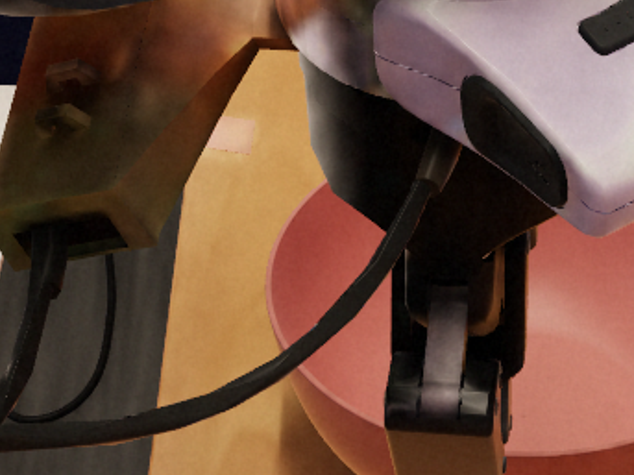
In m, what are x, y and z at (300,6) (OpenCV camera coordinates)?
(-0.004, -0.052, 0.616)

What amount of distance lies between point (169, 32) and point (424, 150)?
0.211 ft

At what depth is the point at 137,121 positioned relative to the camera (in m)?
0.615

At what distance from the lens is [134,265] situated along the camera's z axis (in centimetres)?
217.2

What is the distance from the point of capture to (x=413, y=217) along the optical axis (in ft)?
2.005

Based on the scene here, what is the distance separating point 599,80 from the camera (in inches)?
22.92

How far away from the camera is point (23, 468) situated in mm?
1996

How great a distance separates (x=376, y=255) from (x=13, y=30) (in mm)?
1693

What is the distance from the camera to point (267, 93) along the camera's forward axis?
1091 mm

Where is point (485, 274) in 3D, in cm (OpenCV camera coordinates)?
(4.1, 0.9, 67.0)

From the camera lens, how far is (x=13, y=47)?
2.277 meters

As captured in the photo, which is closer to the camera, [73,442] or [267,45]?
[73,442]

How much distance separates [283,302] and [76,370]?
1179mm

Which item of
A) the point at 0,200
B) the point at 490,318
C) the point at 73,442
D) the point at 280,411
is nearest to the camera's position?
the point at 73,442

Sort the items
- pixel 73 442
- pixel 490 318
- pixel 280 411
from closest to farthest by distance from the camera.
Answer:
pixel 73 442, pixel 490 318, pixel 280 411

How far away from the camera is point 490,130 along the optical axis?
1.953 feet

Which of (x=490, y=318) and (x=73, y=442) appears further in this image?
(x=490, y=318)

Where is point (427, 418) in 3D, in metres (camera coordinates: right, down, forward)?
(0.027, 0.044, 0.664)

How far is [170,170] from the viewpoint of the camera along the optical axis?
61.8 centimetres

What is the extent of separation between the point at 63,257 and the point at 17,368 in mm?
38

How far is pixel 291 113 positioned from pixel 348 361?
164 millimetres

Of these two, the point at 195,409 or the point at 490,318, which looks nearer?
the point at 195,409
